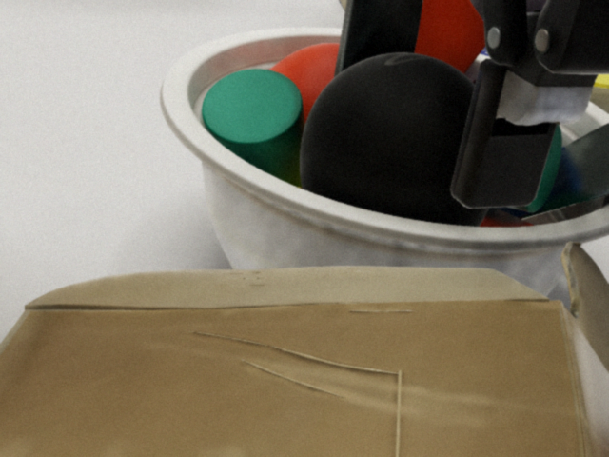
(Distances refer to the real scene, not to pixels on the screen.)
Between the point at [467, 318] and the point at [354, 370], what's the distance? Roughly 2.7 cm.
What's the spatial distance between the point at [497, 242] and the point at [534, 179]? Roughly 2.2 cm.
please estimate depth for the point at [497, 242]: Roughly 29.1 cm.
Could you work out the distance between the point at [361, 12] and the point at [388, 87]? Roughly 3.8 cm.
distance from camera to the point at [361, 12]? Roughly 32.4 cm.
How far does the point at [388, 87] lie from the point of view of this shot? Roughly 29.6 cm.
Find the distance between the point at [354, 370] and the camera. Roughly 21.2 cm.
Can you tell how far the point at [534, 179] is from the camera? Roughly 27.7 cm.
